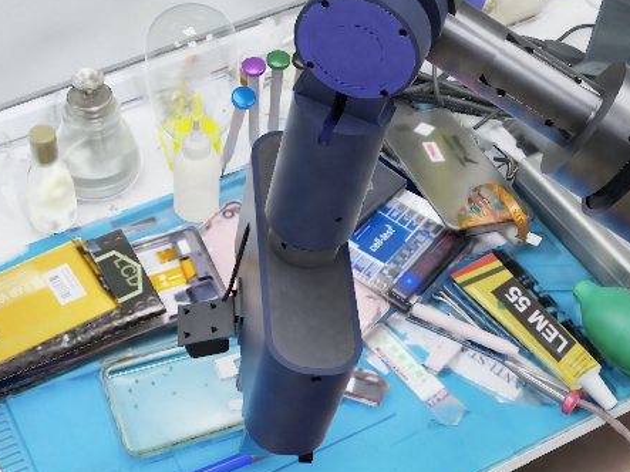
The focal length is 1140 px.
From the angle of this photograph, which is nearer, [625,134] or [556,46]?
[625,134]

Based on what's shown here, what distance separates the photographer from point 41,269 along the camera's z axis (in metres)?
0.827

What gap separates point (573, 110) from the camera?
515mm

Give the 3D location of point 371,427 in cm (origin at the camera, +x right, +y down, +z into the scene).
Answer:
(3.7, 12.9, 80.2)

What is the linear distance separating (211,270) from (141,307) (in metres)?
0.065

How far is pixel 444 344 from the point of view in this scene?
33.29 inches

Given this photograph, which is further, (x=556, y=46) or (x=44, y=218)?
(x=556, y=46)

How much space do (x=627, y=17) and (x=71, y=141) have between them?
438 millimetres

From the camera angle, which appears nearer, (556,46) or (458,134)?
(458,134)

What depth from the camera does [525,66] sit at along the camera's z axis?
512 mm

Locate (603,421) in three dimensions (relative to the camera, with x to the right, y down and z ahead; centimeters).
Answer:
(19.8, 12.7, 84.0)

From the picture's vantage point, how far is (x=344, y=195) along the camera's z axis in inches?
21.37

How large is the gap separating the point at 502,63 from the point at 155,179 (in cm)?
47.6

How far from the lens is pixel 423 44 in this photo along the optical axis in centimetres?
48.3

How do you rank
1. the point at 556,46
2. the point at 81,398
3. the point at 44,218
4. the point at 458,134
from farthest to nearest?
the point at 556,46
the point at 458,134
the point at 44,218
the point at 81,398

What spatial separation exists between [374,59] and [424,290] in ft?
1.277

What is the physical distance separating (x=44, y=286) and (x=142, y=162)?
0.170 metres

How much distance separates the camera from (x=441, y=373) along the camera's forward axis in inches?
32.86

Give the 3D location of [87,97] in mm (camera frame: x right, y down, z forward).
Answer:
(-177, -107, 868)

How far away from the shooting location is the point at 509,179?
0.951 m

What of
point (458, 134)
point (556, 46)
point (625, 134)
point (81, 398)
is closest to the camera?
point (625, 134)

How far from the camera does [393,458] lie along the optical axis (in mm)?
788

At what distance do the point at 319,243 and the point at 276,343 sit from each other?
0.174 feet
